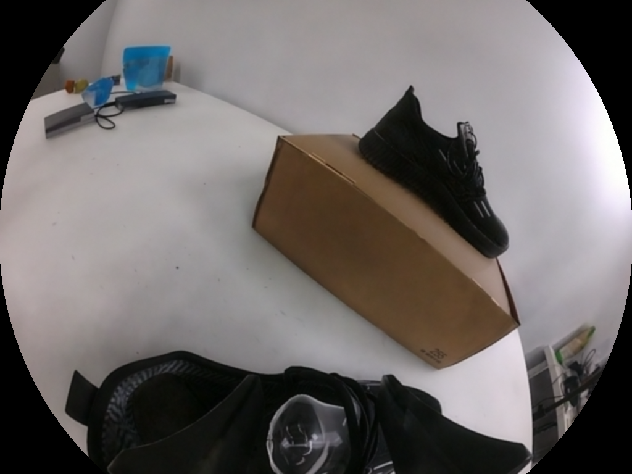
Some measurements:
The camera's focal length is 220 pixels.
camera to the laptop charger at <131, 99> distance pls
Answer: Around 0.370 m.
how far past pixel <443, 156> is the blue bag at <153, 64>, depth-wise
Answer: Around 0.270 m.
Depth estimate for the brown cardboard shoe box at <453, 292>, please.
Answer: Around 0.168 m.
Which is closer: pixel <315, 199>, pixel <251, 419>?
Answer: Pixel <251, 419>.
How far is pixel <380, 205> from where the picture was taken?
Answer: Around 0.176 m.
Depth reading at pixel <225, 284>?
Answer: Around 0.201 m.
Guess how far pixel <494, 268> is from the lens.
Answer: Around 0.225 m.
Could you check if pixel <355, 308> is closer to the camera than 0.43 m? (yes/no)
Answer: Yes.
